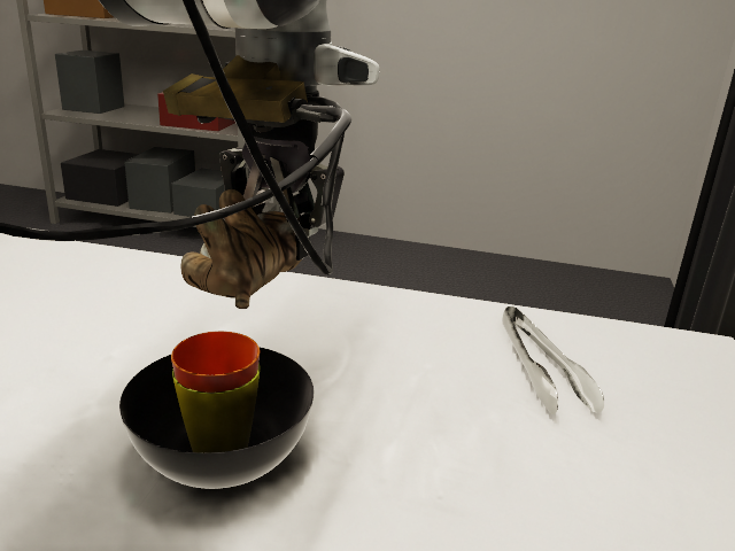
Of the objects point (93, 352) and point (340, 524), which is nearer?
point (340, 524)

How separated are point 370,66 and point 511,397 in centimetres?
38.9

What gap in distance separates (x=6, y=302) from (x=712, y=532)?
2.818 feet

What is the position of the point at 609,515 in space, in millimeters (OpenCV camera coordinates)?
(213, 212, 575)

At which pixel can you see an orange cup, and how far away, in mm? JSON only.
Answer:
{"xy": [192, 366], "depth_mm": 608}

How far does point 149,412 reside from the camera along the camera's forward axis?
62.3cm

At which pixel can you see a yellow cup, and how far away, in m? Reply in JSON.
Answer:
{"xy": [232, 423], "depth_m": 0.576}

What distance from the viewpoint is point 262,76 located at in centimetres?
56.7

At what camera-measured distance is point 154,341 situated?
0.803m

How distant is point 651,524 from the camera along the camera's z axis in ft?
1.868

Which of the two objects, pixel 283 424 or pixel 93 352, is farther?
pixel 93 352

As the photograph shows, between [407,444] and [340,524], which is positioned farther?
[407,444]

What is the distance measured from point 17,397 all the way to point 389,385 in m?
0.396

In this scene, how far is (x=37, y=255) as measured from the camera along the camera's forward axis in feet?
3.341

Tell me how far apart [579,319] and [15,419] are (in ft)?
2.314

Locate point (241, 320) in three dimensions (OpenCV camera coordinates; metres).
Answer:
(-0.166, 0.060, 0.862)

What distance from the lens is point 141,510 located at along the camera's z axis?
1.811ft

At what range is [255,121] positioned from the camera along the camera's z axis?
1.788 ft

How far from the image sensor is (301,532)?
1.771 feet
